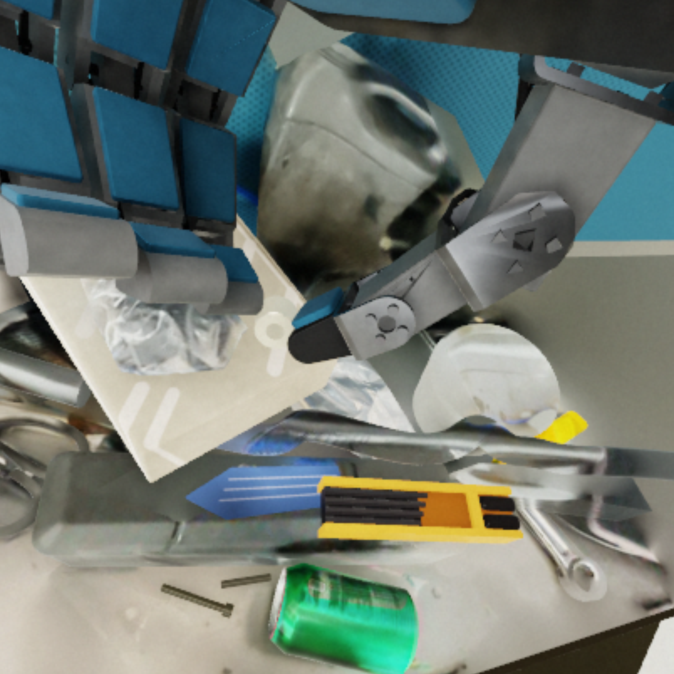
From the lens, the green drink can at pixel (374,646) is about 0.218 metres away.
How much farther the spot at (463,544) is than the spot at (542,145) from the camera: 0.161 metres.
In this image, the spot at (468,371) is behind the spot at (322,364) by roughly 0.170 metres.
Looking at the spot at (483,406) and the spot at (123,86), the one further back is the spot at (483,406).
The spot at (153,368) lies at roughly 0.192 metres from the camera.
Between the green drink can at pixel (374,646) and the spot at (463,544), the distance is 0.101 metres.
